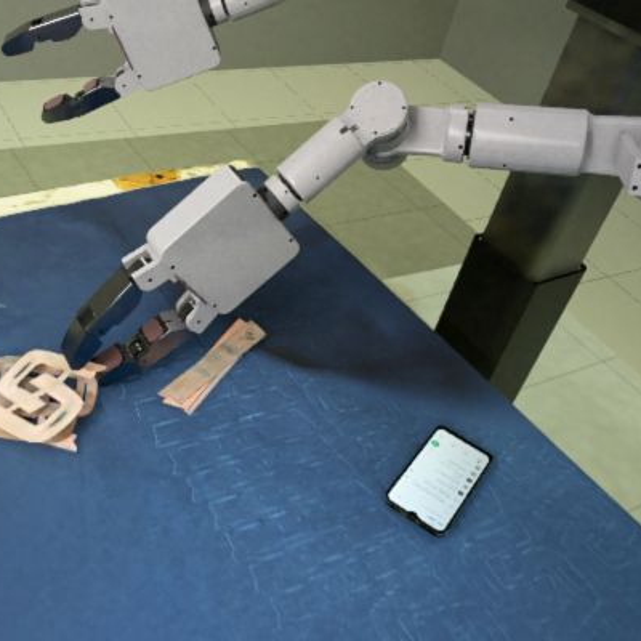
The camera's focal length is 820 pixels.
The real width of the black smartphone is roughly 78 millimetres.
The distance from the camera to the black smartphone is 980 millimetres.
